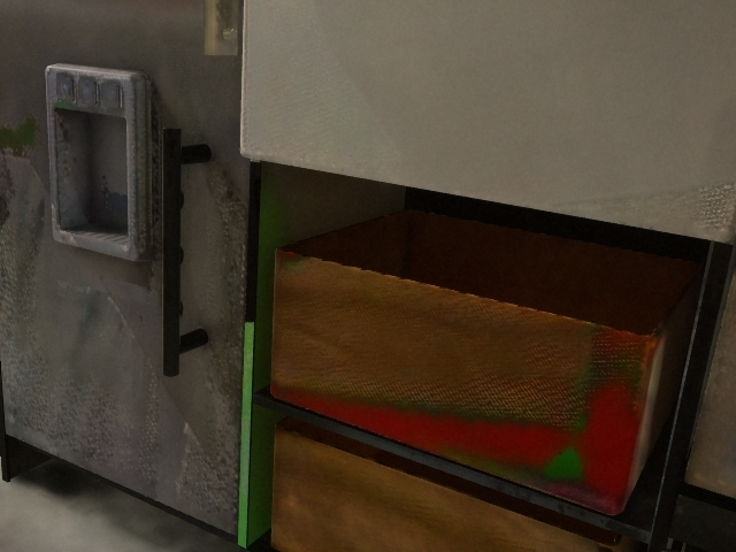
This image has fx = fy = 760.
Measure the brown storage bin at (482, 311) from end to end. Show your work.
True size ~ 31.9 cm
Opposite edges: (273, 306), (677, 393)
Size in pixels = sqrt((677 - 273)**2 + (393 - 306)**2) = 413 px
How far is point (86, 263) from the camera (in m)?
0.721
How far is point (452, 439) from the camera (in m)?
0.554
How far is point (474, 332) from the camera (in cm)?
52.6
